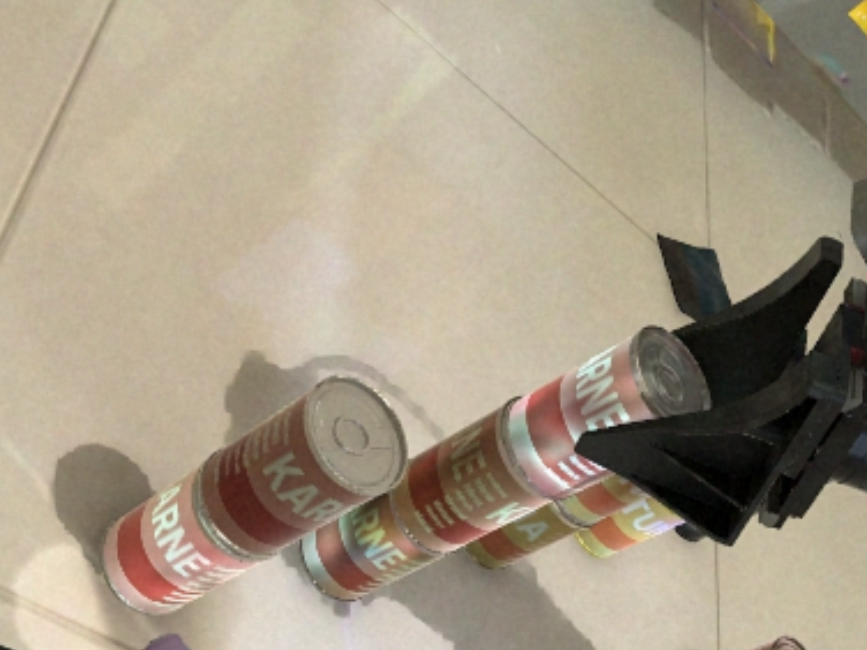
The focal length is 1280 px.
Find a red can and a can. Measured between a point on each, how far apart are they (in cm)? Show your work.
Red can: at (637, 379), depth ≈ 54.8 cm
Can: at (284, 499), depth ≈ 53.0 cm
Gap across the image ≈ 15.7 cm
Depth gap = 54.8 - 53.0 = 1.8 cm
Straight-line distance = √(gap across the image² + depth gap²) = √(15.7² + 1.8²) = 15.8 cm
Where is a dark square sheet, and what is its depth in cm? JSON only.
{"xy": [704, 280], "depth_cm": 117.5}
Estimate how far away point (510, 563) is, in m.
0.805
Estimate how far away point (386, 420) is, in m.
0.550
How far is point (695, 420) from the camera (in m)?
0.535
